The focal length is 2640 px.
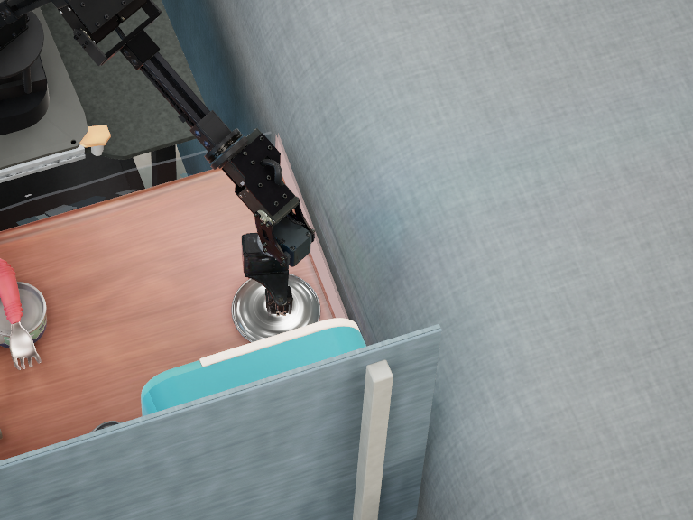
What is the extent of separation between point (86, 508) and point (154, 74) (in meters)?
0.43

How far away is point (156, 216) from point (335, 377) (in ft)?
1.56

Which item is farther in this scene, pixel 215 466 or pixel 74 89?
pixel 74 89

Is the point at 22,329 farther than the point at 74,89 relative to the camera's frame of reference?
No

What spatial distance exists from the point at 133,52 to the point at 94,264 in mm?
316

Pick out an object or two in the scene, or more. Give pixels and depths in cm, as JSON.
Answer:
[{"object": "fork", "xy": [7, 283], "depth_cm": 274.6}]

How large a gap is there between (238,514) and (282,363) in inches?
6.27

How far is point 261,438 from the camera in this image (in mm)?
2495

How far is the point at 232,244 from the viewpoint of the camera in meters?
2.84

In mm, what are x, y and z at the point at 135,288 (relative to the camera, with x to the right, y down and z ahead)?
(-224, 30, 2804)

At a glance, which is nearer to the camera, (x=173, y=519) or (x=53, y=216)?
(x=173, y=519)

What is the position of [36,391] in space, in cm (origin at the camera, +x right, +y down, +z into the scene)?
(-32.1, 13.6, 273.6)

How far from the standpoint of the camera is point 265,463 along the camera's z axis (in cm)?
254.4

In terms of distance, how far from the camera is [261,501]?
102.84 inches

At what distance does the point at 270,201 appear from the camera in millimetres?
2596

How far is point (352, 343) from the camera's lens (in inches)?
102.81

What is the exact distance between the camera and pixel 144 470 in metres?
2.46

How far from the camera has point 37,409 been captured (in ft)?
8.94
